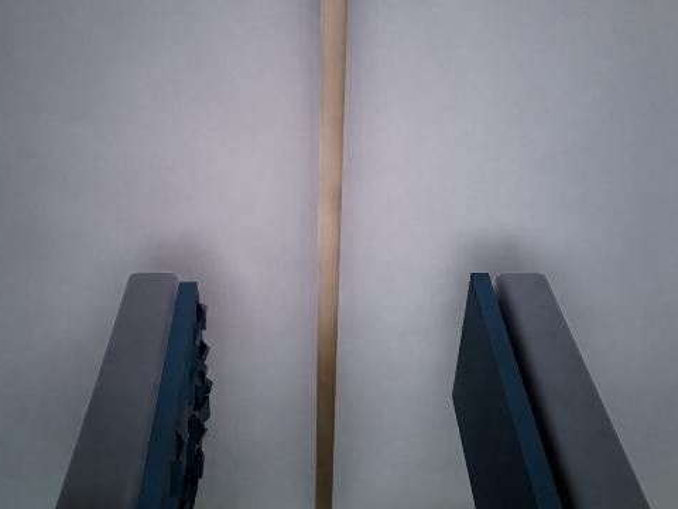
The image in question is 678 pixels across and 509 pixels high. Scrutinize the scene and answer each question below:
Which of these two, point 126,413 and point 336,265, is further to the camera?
point 336,265

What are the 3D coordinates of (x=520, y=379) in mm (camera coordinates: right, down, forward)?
(18, 12, 81)

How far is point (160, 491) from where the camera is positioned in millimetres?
70

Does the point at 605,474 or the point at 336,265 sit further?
the point at 336,265

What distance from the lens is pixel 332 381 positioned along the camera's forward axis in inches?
4.74

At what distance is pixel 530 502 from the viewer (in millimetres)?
71

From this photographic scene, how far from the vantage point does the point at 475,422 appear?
9.3cm

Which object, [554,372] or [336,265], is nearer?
[554,372]

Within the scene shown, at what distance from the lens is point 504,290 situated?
93 mm

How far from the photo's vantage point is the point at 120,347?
0.083 m

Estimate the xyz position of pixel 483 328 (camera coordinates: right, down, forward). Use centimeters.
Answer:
(1.6, 0.8, 8.9)

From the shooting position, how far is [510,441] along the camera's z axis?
3.06 inches

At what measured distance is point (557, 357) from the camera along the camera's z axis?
8.4 centimetres
